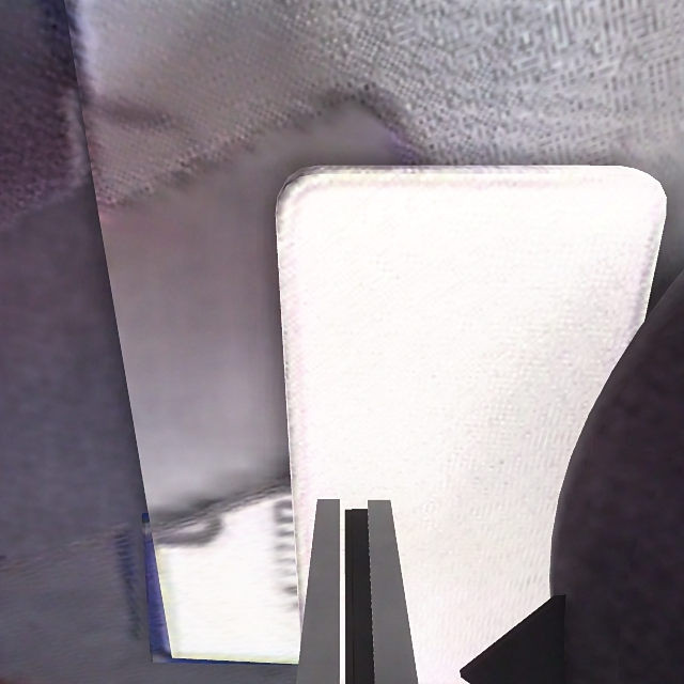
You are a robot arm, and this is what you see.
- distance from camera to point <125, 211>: 13.3 centimeters.
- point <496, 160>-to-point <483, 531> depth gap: 2.9 centimeters.
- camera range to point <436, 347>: 13.2 centimeters.
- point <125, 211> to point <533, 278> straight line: 8.5 centimeters.
